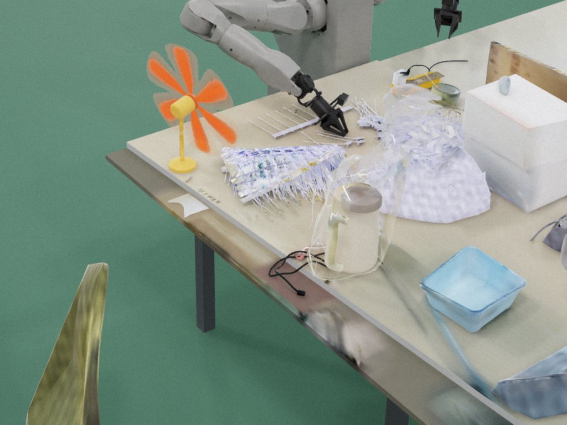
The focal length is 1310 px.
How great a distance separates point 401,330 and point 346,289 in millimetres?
234

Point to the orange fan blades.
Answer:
(213, 89)

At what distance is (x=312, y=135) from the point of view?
14.770 feet

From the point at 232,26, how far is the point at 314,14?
0.443m

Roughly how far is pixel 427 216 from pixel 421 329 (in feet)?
1.778

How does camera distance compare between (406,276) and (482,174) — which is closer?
(406,276)

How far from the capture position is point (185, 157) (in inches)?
170.25

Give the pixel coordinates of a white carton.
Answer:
(536,142)

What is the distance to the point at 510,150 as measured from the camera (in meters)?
4.083

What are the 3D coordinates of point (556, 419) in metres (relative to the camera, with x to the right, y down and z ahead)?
(0.691, 0.524, 3.326)

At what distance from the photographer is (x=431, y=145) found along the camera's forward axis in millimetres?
4216

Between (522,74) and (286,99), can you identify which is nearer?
(522,74)

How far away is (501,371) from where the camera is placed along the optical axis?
3.479 m

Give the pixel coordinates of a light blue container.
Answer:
(478, 298)

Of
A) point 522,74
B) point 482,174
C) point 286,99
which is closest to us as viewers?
point 482,174

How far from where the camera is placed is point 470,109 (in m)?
4.188

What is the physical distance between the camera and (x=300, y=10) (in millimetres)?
4756

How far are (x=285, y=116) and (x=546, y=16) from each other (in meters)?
1.393

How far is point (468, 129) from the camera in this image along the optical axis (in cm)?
423.1

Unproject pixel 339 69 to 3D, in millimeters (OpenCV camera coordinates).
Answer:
(208, -535, 4899)
